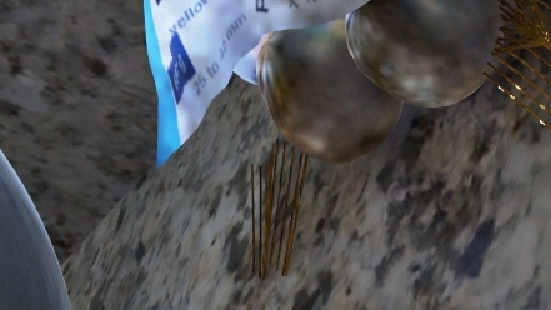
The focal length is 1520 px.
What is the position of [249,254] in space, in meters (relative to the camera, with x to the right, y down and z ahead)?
(-0.008, 0.029, 0.440)

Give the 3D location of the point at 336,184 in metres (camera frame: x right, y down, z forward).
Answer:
(0.016, 0.008, 0.405)

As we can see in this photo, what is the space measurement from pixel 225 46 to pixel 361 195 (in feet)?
0.179

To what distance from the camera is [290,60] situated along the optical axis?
1.202 ft

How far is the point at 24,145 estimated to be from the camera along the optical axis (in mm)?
567

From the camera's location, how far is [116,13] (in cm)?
50.7

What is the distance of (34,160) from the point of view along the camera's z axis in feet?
1.881

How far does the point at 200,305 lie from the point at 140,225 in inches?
3.77

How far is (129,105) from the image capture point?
543 millimetres

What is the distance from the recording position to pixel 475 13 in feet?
1.090

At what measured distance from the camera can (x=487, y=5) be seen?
1.101ft

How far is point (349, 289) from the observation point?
1.217ft

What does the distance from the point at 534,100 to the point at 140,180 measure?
0.912ft

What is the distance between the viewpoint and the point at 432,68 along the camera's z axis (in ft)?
1.083

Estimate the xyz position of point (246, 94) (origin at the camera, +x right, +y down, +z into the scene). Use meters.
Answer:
(-0.010, -0.020, 0.503)
